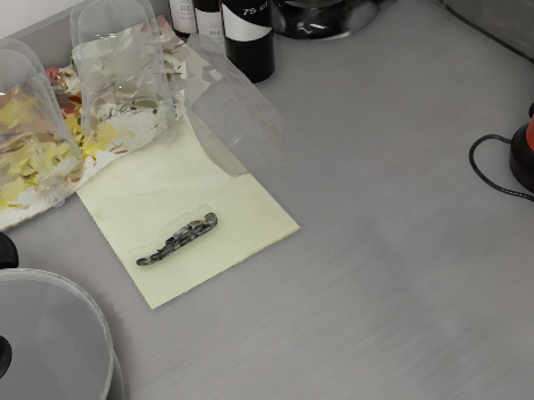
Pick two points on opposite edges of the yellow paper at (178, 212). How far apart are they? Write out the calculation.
True size ≈ 19.1 cm
Opposite edges: (115, 254), (234, 177)
Apparent size = √((234 − 115)² + (254 − 177)²) = 142 px
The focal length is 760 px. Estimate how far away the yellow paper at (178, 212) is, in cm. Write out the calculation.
Depth = focal length × true size / apparent size = 760 × 19.1 / 142 = 102.2 cm
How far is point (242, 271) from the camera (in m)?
0.91
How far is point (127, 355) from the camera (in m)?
0.86
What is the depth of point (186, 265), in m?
0.93
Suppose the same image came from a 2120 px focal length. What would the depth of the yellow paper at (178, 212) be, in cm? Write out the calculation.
Depth = focal length × true size / apparent size = 2120 × 19.1 / 142 = 285.2 cm
